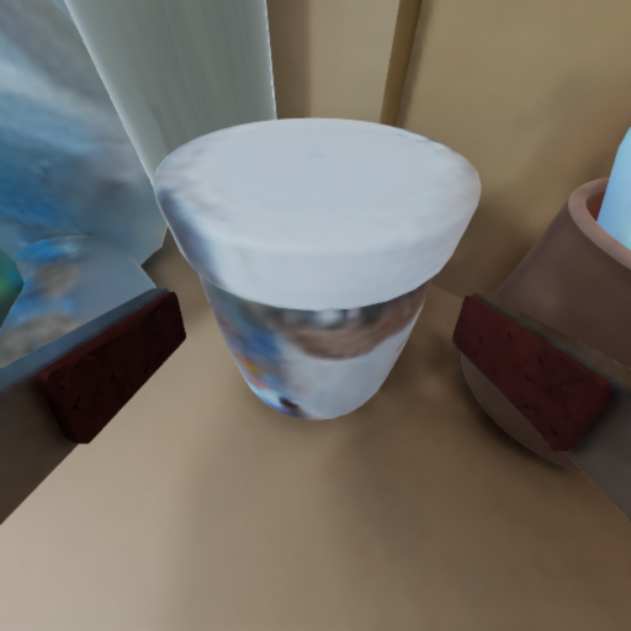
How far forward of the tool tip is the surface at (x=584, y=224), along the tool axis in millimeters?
7 mm

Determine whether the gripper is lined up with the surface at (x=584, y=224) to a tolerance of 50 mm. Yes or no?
no

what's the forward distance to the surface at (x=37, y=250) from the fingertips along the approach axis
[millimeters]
86 mm

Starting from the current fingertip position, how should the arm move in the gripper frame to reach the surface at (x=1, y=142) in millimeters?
161 mm to the left, 60 mm up, 79 mm forward

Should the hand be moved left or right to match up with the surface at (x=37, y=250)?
left

